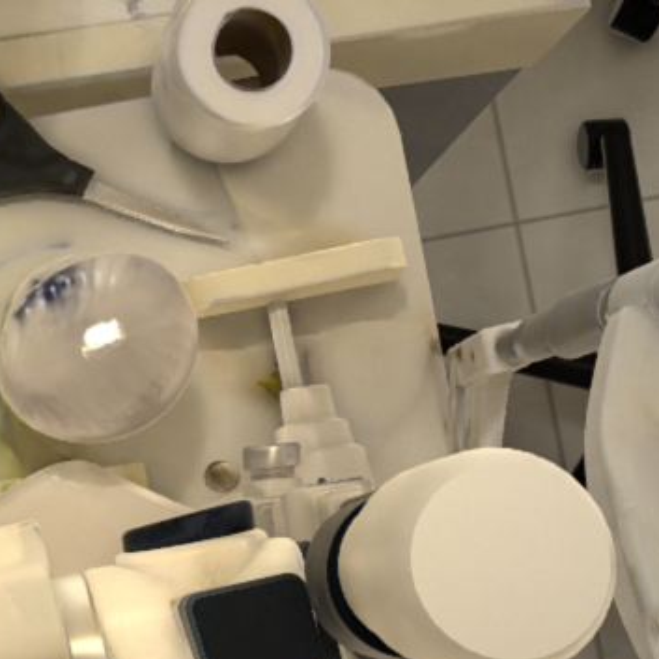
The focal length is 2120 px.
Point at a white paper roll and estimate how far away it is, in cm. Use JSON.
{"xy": [275, 107], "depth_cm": 105.0}
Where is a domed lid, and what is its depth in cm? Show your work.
Location: (55, 359)
Edges: (26, 423), (173, 276)
Size in the image = sqrt((173 - 26)^2 + (423 - 276)^2) = 208 px
True size ≈ 10.4 cm
Depth = focal length * true size / size in the image = 2120 * 10.4 / 208 = 106.0 cm
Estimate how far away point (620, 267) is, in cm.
189.0
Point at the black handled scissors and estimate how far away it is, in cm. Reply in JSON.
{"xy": [17, 167], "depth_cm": 113.9}
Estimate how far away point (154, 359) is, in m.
1.04
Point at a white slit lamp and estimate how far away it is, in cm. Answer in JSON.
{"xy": [288, 594], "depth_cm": 68.7}
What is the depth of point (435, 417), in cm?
114.7
